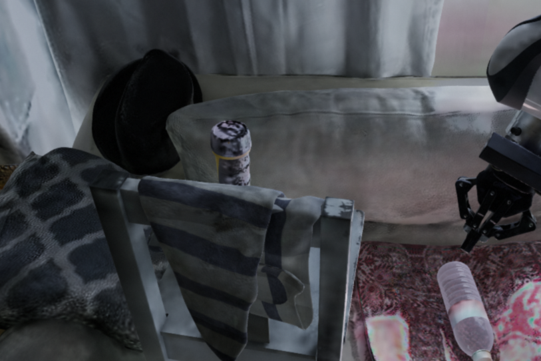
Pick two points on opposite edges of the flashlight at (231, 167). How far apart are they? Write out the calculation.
Actual size ≈ 4.2 cm
Edge pixels: (216, 169), (248, 166)
Apparent size = √((248 - 216)² + (169 - 166)²) = 32 px
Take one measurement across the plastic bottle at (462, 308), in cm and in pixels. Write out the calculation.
Actual size ≈ 6.1 cm
Edge pixels: (447, 313), (482, 302)
Apparent size = √((482 - 447)² + (313 - 302)²) = 37 px
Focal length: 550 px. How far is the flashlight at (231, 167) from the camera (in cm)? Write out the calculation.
Depth = focal length · actual size / apparent size = 550 · 4.2 / 32 = 72.2 cm
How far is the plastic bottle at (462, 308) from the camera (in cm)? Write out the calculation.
Depth = focal length · actual size / apparent size = 550 · 6.1 / 37 = 90.7 cm
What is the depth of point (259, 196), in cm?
53.7
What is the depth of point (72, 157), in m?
1.02
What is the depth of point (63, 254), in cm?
82.1
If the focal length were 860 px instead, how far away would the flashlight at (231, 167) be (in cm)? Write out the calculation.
Depth = focal length · actual size / apparent size = 860 · 4.2 / 32 = 112.9 cm
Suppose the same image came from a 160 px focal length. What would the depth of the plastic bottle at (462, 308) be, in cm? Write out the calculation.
Depth = focal length · actual size / apparent size = 160 · 6.1 / 37 = 26.4 cm
